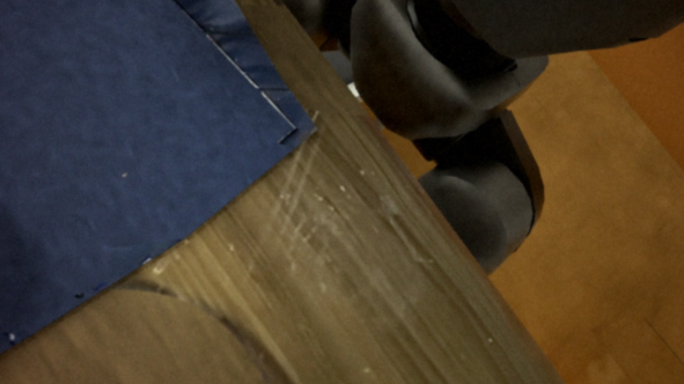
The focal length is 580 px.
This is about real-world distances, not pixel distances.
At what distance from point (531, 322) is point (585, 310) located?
14.7 cm

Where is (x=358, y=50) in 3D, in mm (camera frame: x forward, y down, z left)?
(439, -108, -12)

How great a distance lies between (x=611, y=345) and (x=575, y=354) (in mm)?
102

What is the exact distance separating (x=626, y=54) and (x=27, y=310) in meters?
1.720

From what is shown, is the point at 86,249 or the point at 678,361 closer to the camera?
the point at 86,249

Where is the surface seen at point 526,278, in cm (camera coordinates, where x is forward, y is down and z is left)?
(124.7, 18.6, -39.7)

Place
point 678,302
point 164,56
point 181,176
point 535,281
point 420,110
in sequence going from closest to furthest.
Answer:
point 181,176 < point 164,56 < point 420,110 < point 535,281 < point 678,302

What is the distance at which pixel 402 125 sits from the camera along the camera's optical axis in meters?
0.447

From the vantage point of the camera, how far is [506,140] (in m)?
0.440

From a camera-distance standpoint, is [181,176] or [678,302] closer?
[181,176]

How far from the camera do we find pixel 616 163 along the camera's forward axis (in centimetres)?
145.9

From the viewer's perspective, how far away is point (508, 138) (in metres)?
0.440

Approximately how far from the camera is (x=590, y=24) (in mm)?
263

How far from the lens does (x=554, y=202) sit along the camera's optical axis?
1.347 m

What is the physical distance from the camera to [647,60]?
165.1 centimetres

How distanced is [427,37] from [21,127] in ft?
0.827

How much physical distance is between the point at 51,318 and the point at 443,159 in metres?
0.304

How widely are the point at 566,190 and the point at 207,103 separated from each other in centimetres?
120.6

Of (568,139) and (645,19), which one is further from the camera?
(568,139)

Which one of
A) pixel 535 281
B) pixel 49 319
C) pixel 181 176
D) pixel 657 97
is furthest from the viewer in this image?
pixel 657 97

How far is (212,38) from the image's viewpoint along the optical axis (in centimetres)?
35.1

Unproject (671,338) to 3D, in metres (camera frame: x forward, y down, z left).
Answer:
(1.319, 0.335, -0.756)

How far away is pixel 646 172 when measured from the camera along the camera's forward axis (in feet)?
4.865
